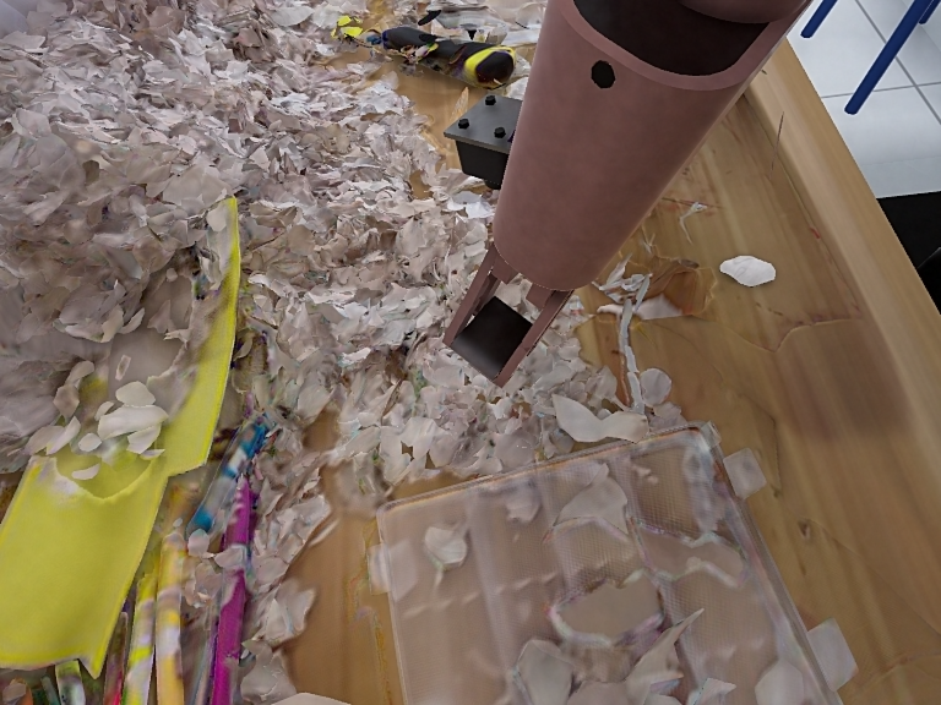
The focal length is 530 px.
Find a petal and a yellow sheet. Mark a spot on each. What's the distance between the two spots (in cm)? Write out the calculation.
Petal: at (576, 414), depth: about 29.3 cm
Yellow sheet: at (91, 540), depth: about 27.5 cm
Gap in the image plane: about 26.1 cm
Depth gap = 29.3 - 27.5 = 1.8 cm
Distance = sqrt(gap in the image plane^2 + depth gap^2) = sqrt(26.1^2 + 1.8^2) = 26.2 cm
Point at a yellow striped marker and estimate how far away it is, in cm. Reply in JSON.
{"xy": [164, 601], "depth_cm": 27.6}
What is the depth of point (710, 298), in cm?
33.9
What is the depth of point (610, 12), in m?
0.102
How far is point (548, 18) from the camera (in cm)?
10.6
